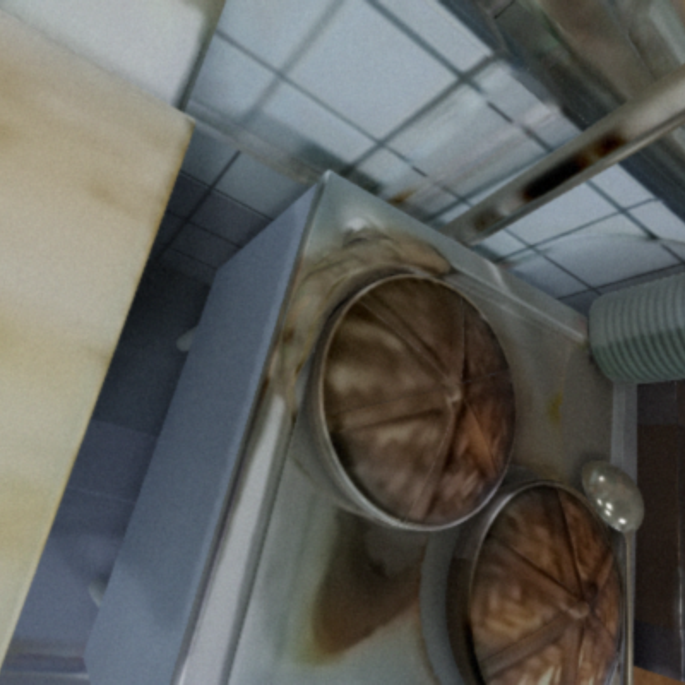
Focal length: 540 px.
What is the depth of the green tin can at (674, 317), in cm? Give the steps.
Real size ≈ 14.7 cm
Edges: (670, 275), (682, 378)
Size in the image = √((682 - 670)² + (378 - 275)²) = 104 px
Depth = focal length × real size / size in the image = 540 × 14.7 / 104 = 76.3 cm
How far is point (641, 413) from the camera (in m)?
0.87
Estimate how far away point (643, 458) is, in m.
0.84
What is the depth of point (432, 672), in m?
0.59
